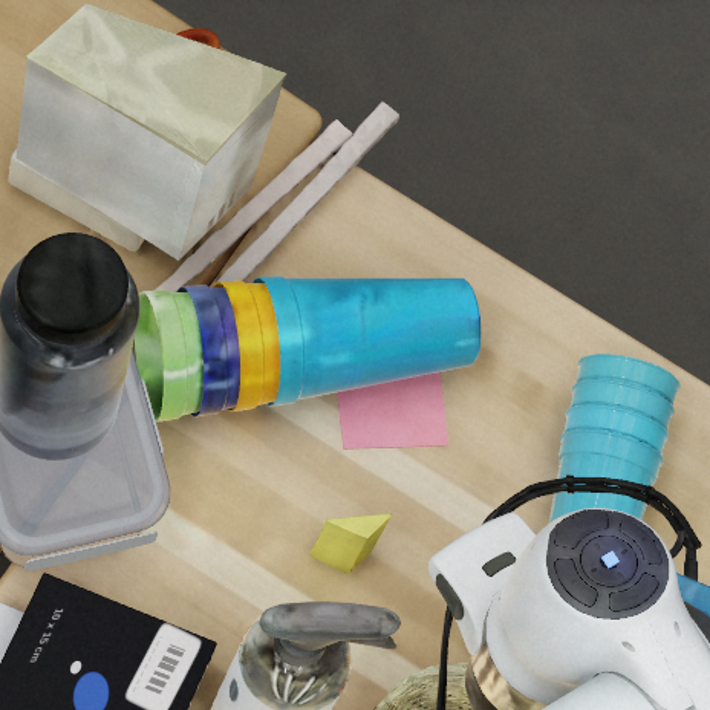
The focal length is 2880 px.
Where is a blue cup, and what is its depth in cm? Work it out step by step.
Location: (334, 334)
Edge pixels: (364, 278), (376, 383)
Size in pixels = sqrt((376 - 364)**2 + (383 - 278)**2) = 106 px
True size ~ 7.4 cm
Distance = focal length * true size / size in pixels = 2880 * 7.4 / 106 = 201.1 cm
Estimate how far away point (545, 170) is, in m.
3.276
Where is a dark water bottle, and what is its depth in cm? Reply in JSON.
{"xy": [52, 407], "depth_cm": 185.0}
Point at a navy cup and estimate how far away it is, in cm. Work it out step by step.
Location: (211, 331)
Edge pixels: (204, 284), (219, 413)
Size in pixels = sqrt((219 - 204)**2 + (413 - 284)**2) = 130 px
True size ~ 9.0 cm
Distance = focal length * true size / size in pixels = 2880 * 9.0 / 130 = 199.4 cm
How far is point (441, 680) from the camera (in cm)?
182.9
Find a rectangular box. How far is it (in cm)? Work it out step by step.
Location: (143, 140)
Edge pixels: (23, 94), (255, 174)
Size in pixels = sqrt((255 - 23)**2 + (174 - 94)**2) = 245 px
True size ~ 17.6 cm
Distance = focal length * true size / size in pixels = 2880 * 17.6 / 245 = 206.9 cm
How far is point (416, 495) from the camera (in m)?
2.053
